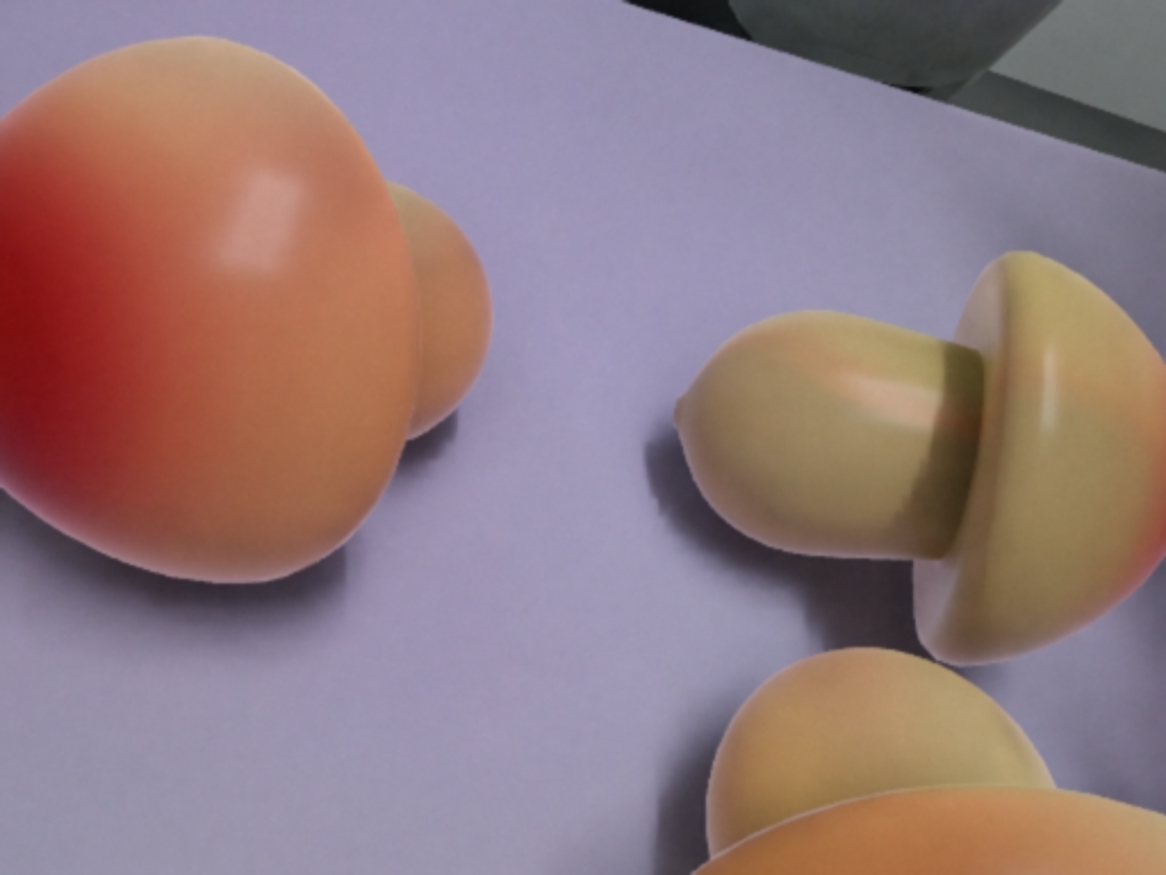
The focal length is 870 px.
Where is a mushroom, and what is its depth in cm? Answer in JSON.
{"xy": [980, 511], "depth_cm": 11.8}
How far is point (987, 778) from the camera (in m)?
0.09
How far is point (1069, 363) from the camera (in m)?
0.12
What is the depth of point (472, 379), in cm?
13.4
